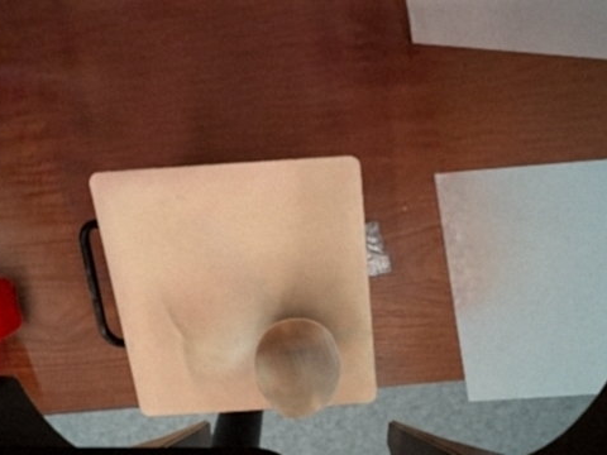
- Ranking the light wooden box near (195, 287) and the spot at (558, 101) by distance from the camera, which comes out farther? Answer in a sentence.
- My answer is the spot at (558, 101).
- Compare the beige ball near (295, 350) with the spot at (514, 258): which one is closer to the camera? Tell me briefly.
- The beige ball near (295, 350), by the look of it.
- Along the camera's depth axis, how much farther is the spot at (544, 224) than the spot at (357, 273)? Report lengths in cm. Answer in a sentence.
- The spot at (544, 224) is farther by 10.2 cm.
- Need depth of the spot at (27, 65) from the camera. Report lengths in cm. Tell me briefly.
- About 26.7 cm.
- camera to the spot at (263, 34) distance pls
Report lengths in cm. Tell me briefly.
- Close to 27.0 cm.
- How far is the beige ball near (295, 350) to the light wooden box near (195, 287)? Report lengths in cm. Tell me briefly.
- Close to 7.5 cm.
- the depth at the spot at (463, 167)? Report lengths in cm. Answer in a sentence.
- That's 29.6 cm.
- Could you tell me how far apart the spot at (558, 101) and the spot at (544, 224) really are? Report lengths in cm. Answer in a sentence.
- I get 10.1 cm.
